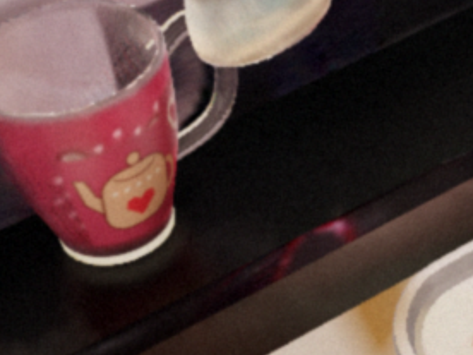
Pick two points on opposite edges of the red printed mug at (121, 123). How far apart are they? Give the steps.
Actual size ≈ 10.6 cm
Edge pixels: (31, 8), (172, 187)
Size in the image = √((172 − 31)² + (187 − 8)²) = 228 px
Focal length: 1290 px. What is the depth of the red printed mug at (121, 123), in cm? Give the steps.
Depth = focal length × actual size / size in the image = 1290 × 10.6 / 228 = 60.0 cm
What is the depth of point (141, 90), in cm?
56.9
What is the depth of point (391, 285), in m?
0.704
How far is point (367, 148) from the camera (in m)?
0.688
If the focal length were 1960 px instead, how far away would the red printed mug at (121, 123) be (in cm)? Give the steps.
Depth = focal length × actual size / size in the image = 1960 × 10.6 / 228 = 91.1 cm
